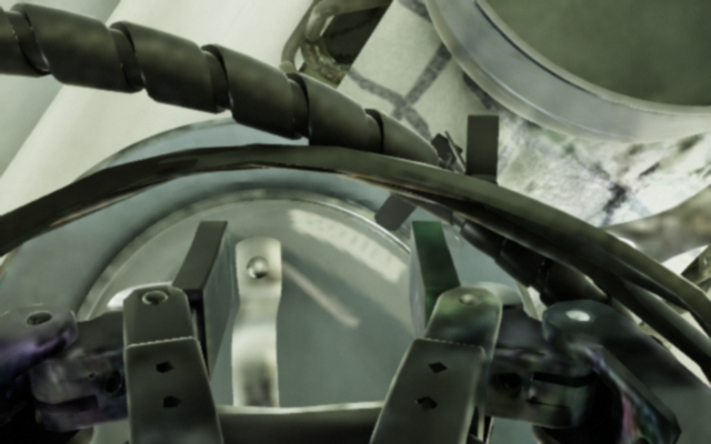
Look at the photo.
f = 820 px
What depth would a depth sensor at the camera report for the surface at <670, 77>? Reply in plain English. Answer: Looking through the camera, the surface at <670, 77> is about 13 inches away.
Could you work out the distance between the surface at <384, 88> and the surface at <490, 208>? Reply in plain English. Answer: As the crow flies, the surface at <384, 88> to the surface at <490, 208> is 8 inches.
When you look at this photo, can you tell me which of the two, the surface at <336, 172> or the surface at <102, 246>, is positioned farther away from the camera that took it? Reply in plain English. Answer: Of the surface at <336, 172> and the surface at <102, 246>, the more distant from the viewpoint is the surface at <102, 246>.
Of the two, the surface at <384, 88> and the surface at <40, 399>, which is closest to the camera? Reply in plain English. Answer: Of the surface at <384, 88> and the surface at <40, 399>, the one in front from the camera's view is the surface at <40, 399>.
What's the distance from my viewpoint to the surface at <131, 252>? Reply in plain English. Answer: The camera sees the surface at <131, 252> at a depth of 13 inches.
